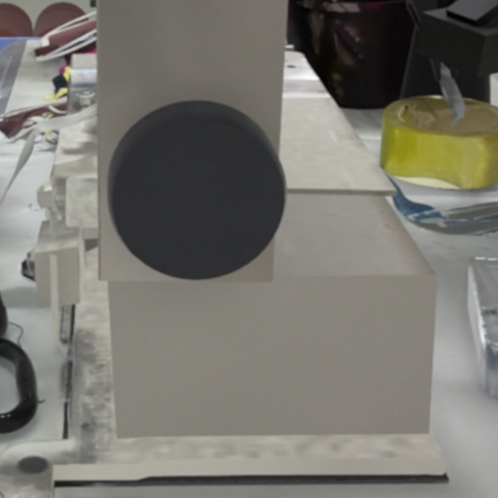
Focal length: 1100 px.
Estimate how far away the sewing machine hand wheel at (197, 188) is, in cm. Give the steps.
Real size ≈ 7.7 cm
Opposite edges: (197, 99), (197, 280)
Size in pixels = 280 - 99 = 181 px
Depth = focal length * real size / size in pixels = 1100 * 7.7 / 181 = 46.8 cm
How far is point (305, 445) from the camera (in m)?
0.53
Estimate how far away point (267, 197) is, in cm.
45.5
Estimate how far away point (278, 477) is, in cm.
52.0
